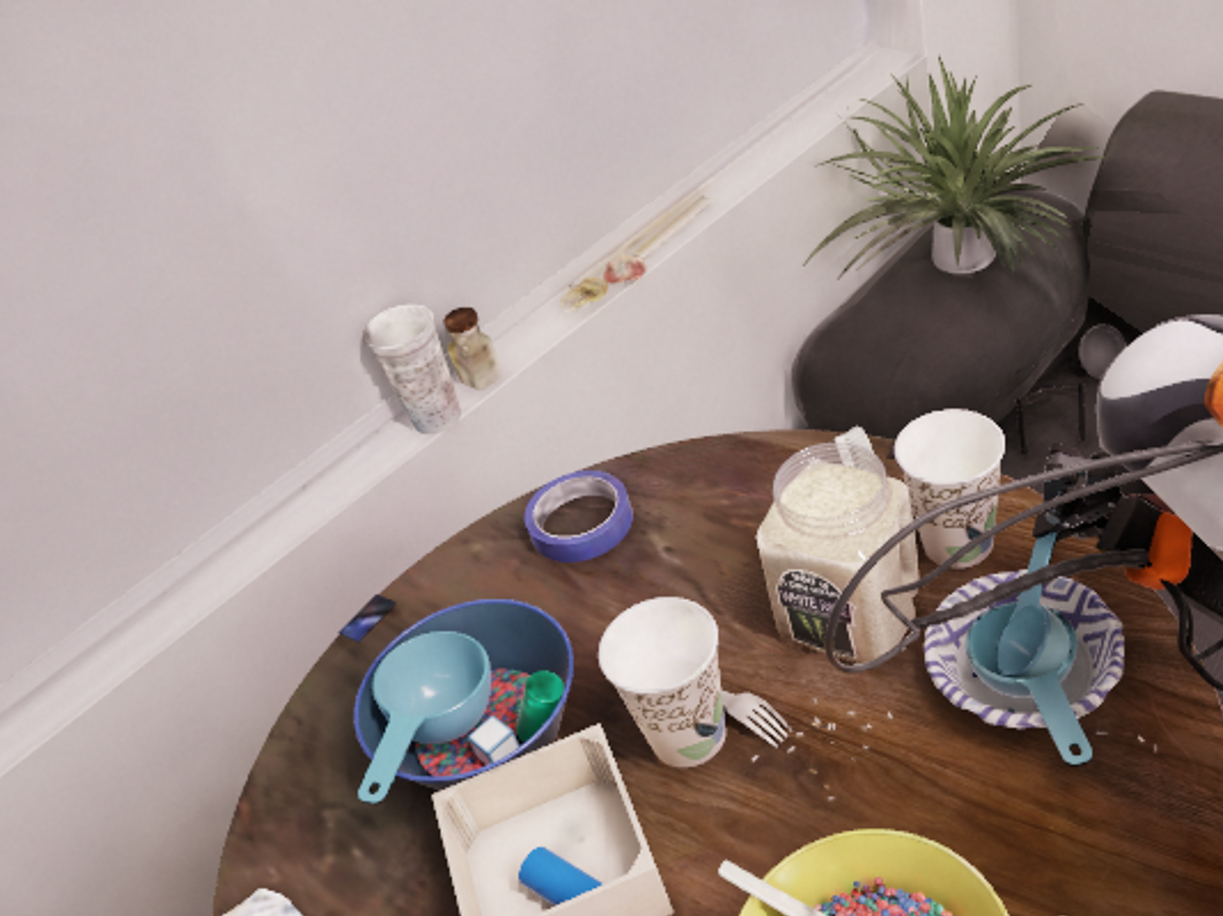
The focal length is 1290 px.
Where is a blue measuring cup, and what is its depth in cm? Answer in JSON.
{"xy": [437, 694], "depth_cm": 106.0}
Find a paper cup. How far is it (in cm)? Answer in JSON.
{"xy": [689, 724], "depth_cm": 94.4}
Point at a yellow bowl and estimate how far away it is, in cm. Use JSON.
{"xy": [907, 855], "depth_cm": 84.1}
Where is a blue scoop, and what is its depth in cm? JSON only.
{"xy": [1031, 634], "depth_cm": 99.2}
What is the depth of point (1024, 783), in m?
0.926
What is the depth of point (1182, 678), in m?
0.968
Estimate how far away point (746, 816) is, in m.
0.946
